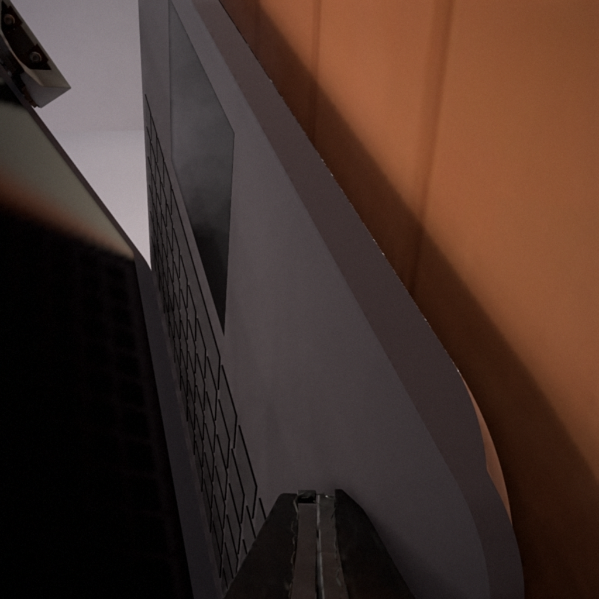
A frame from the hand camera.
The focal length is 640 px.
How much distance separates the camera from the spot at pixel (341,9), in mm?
127 mm.
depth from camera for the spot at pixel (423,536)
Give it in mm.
69 mm.
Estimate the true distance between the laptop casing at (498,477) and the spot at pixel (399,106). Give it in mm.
65 mm.
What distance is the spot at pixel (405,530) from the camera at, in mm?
74 mm.
